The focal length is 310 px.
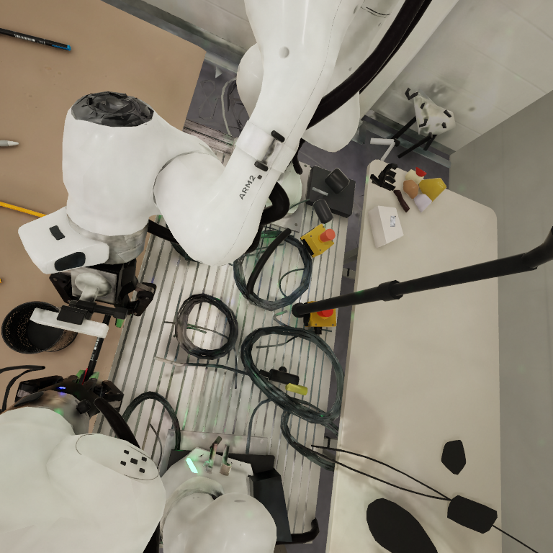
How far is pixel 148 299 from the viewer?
0.47 meters

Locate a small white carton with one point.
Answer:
(387, 232)

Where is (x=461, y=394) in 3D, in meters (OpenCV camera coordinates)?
(0.593, 0.379, 0.996)

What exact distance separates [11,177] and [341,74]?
2.106ft

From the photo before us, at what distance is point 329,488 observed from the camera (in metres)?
1.62

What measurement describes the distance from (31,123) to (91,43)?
0.24 m

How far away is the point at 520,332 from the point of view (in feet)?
5.40

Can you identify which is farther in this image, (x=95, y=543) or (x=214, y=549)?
(x=214, y=549)

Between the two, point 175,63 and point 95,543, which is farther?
point 175,63

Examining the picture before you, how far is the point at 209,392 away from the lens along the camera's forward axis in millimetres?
788

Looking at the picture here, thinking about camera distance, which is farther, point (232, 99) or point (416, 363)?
point (232, 99)

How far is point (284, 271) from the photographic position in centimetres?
92.5

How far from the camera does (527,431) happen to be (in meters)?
1.51

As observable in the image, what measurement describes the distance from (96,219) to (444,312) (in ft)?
3.42

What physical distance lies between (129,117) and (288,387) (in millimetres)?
695

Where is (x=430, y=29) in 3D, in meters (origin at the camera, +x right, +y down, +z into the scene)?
(0.726, -1.162, 1.462)

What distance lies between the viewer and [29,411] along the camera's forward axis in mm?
297

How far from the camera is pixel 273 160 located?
30.1cm
